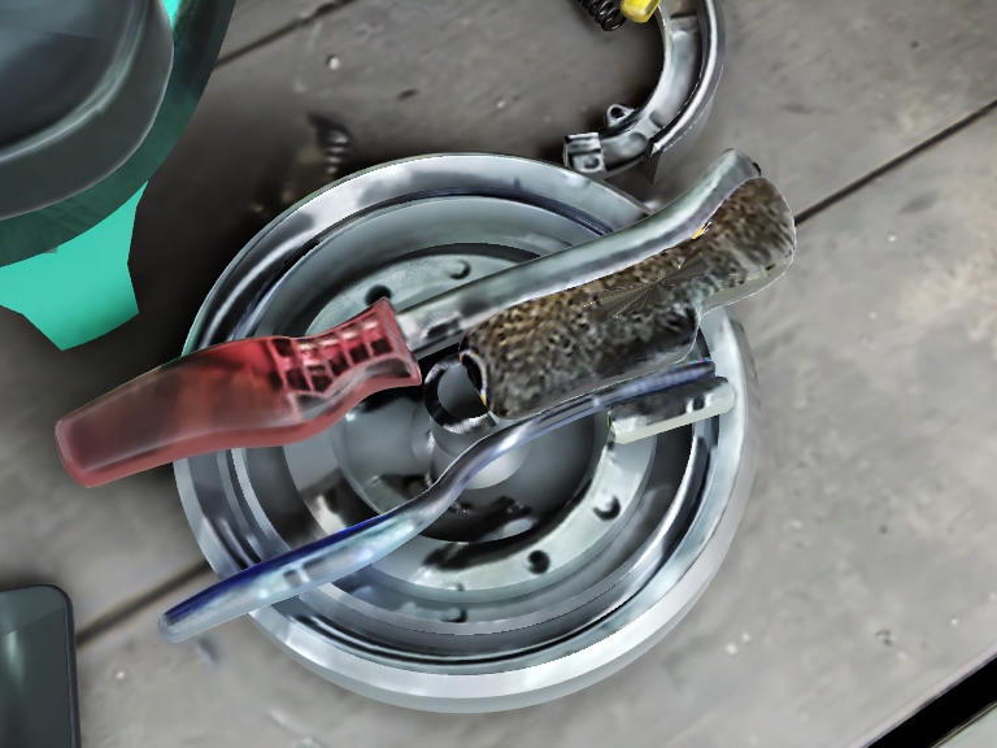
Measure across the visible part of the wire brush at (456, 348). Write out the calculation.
Physical span ~ 23.8 cm
Endpoints: (95, 486), (793, 220)
Span in pixels = sqrt((793 - 95)**2 + (486 - 220)**2) = 747 px
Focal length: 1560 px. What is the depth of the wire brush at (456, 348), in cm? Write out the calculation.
Distance = focal length * physical span / span in pixels = 1560 * 23.8 / 747 = 49.7 cm
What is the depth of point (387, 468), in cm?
51.7
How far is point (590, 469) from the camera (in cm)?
51.3
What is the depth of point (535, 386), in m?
0.48
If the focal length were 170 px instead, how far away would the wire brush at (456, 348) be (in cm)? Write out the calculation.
Distance = focal length * physical span / span in pixels = 170 * 23.8 / 747 = 5.4 cm
